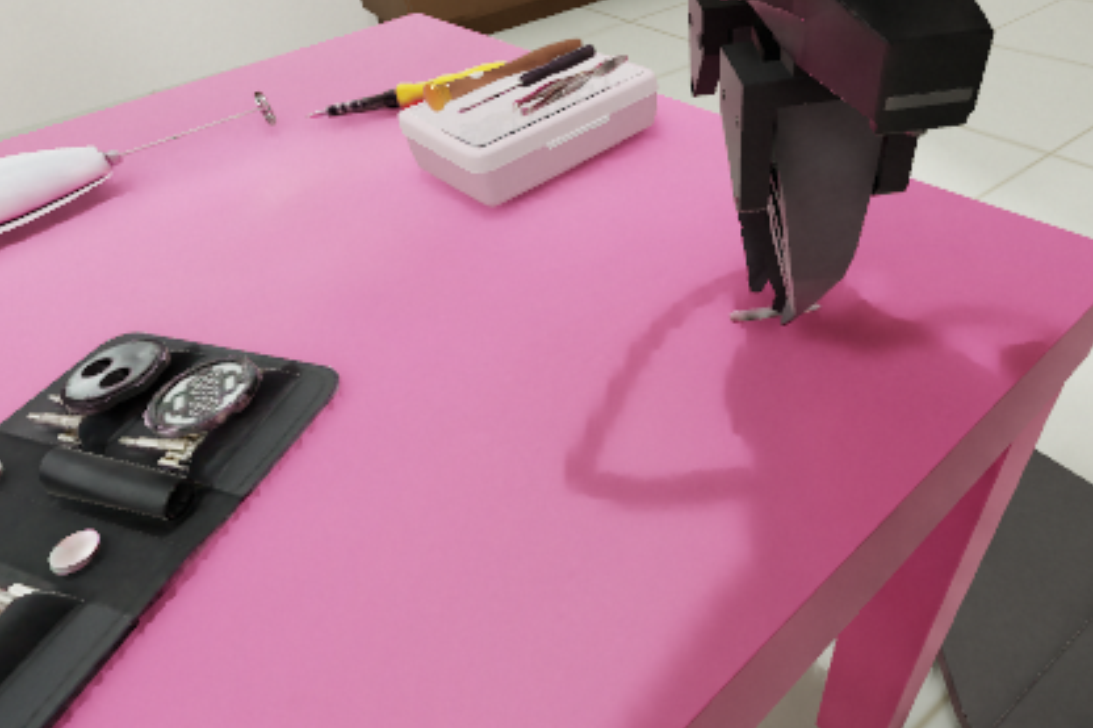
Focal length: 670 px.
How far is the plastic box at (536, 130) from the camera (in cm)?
33.5
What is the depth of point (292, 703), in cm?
14.7
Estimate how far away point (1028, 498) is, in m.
0.609
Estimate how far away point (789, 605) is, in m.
0.152
